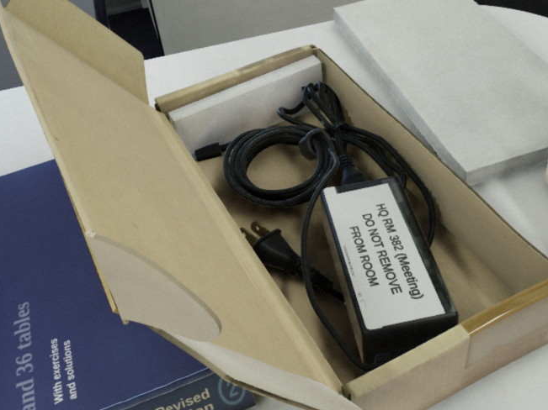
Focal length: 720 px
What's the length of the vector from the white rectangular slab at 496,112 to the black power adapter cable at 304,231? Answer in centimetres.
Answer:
17.5 cm
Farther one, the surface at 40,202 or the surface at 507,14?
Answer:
the surface at 507,14
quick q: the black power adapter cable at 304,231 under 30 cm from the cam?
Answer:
no
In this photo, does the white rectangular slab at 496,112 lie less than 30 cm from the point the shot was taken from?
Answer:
no
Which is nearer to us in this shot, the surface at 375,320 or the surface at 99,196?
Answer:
the surface at 99,196
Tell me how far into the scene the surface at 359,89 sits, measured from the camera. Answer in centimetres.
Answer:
47.0 cm
